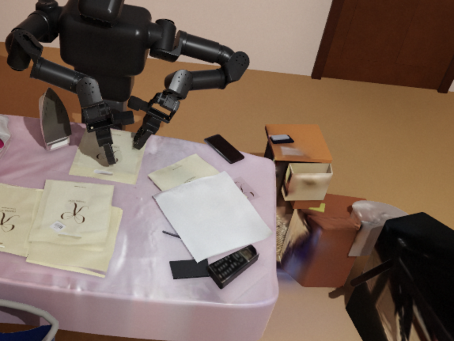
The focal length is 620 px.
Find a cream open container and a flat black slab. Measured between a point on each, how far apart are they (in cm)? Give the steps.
Cream open container: at (305, 180), depth ≈ 269.7 cm
Flat black slab: at (186, 269), depth ≈ 205.3 cm
Gap in the image plane ≈ 58.8 cm
Depth gap = 269.7 - 205.3 = 64.4 cm
Straight-line distance = √(gap in the image plane² + depth gap²) = √(58.8² + 64.4²) = 87.2 cm
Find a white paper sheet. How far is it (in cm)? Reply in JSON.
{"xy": [212, 218], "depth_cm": 224.3}
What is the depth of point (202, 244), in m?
2.145
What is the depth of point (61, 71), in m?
2.132
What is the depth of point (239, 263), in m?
2.067
